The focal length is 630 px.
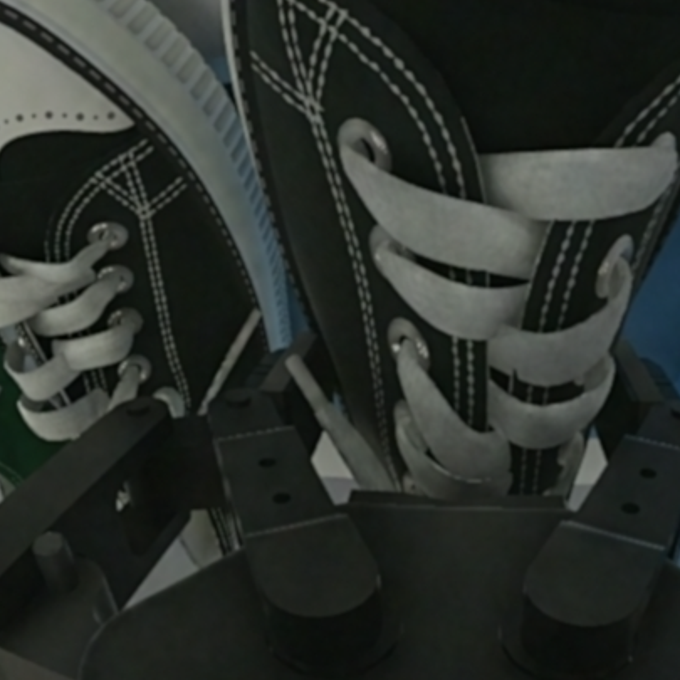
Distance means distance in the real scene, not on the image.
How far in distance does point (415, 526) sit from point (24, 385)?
12.1cm

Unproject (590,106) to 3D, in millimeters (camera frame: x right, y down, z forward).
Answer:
(30, -28, 69)

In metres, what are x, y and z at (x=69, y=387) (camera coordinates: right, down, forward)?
(-0.080, 0.014, 0.175)

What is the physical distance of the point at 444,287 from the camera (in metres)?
0.08

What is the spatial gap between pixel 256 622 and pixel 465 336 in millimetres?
46

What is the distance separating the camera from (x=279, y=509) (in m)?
0.08

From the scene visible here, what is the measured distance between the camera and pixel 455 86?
0.236 ft

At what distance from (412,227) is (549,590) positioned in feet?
0.15

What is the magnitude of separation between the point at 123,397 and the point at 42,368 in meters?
0.03

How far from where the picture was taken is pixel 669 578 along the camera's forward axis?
65mm

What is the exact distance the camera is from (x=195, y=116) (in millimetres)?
135

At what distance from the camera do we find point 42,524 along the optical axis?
81 mm

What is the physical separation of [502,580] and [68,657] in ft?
0.18

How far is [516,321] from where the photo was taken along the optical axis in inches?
3.34

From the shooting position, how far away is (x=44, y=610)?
0.07 m

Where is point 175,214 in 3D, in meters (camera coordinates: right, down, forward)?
(-0.041, -0.030, 0.149)

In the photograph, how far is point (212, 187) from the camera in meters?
0.15
